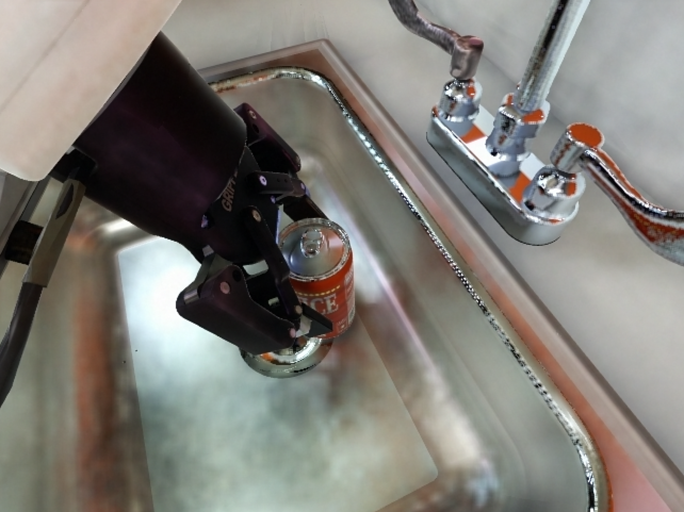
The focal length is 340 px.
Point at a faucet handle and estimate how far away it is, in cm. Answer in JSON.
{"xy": [577, 147], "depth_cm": 16.9}
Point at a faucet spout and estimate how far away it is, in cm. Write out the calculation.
Location: (560, 37)
Endpoints: (538, 37), (566, 50)
Apparent size = √((566 − 538)² + (50 − 37)²) = 31 px
True size ≈ 1.6 cm
Depth = focal length × true size / apparent size = 340 × 1.6 / 31 = 17.5 cm
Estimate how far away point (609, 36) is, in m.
0.227
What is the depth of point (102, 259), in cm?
35.8
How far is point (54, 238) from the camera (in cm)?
10.9
